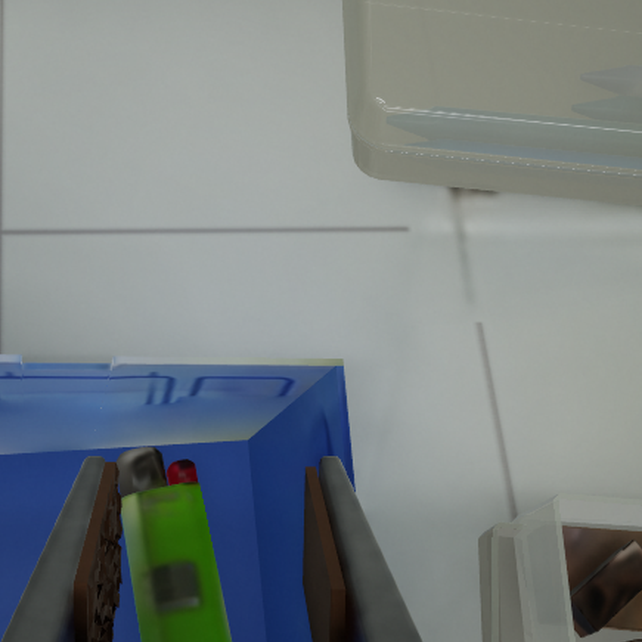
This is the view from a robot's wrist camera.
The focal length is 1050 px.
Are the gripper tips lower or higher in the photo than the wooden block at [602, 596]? higher
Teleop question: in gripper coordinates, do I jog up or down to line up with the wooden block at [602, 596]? down
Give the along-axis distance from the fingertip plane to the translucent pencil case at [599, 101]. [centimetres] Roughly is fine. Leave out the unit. 16
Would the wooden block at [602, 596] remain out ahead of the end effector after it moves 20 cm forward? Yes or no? no
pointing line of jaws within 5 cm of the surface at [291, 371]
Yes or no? yes
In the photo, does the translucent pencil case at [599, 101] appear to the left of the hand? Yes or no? no
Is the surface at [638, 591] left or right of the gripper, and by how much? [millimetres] 116 to the right
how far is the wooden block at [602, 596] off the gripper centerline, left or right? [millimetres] 106 to the right
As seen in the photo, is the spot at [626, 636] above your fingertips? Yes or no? no
